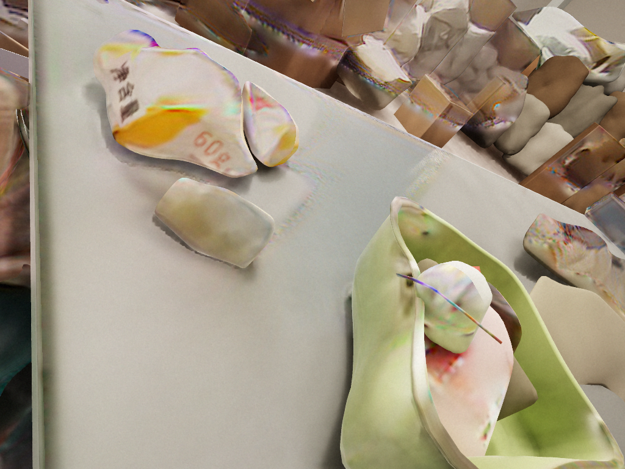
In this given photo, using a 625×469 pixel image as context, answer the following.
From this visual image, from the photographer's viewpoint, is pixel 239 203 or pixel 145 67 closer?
pixel 239 203

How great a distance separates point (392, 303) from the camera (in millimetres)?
336

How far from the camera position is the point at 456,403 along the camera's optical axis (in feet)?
1.054

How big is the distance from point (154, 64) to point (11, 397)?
0.320 meters

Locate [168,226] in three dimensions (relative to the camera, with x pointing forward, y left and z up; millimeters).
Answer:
(336, 122, 6)

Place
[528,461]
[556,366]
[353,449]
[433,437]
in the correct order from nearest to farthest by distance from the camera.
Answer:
[433,437] → [353,449] → [528,461] → [556,366]

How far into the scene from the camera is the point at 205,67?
17.40 inches

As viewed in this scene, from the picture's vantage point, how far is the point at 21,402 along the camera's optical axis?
0.325 m

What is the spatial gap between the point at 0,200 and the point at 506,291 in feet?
1.726

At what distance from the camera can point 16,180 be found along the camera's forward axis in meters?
0.364

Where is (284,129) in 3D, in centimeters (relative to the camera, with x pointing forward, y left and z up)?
(47.9, 3.4, 12.7)

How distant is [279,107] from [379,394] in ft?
1.265

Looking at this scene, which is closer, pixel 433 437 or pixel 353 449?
pixel 433 437

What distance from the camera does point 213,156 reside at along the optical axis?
0.410m

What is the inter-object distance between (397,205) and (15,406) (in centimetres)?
37.1

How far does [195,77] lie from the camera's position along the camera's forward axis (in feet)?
1.374

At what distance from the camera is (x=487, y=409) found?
1.090 ft
